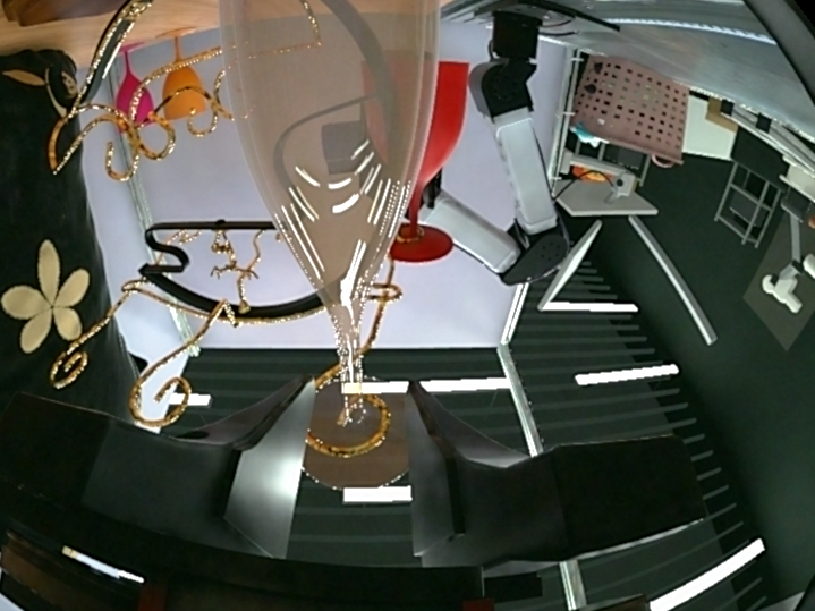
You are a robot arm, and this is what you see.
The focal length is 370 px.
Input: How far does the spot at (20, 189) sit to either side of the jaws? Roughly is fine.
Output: Left: 0.29 meters
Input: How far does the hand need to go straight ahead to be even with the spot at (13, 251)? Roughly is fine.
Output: Approx. 0.08 meters
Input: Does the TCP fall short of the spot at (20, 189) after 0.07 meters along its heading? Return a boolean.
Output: True
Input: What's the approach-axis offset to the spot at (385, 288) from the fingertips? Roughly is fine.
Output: Approx. 0.11 meters
